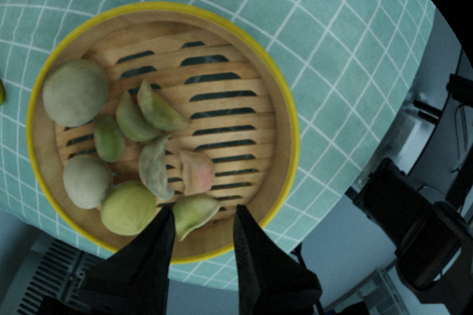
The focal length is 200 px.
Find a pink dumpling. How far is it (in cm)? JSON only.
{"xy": [193, 162], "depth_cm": 15.4}
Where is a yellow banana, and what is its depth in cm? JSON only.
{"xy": [1, 101], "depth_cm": 12.5}
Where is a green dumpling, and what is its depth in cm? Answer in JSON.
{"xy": [105, 148], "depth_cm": 14.2}
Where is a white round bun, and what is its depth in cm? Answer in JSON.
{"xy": [85, 187], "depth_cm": 13.2}
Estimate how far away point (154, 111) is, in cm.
12.8
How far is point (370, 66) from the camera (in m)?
0.140
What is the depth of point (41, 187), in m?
0.131
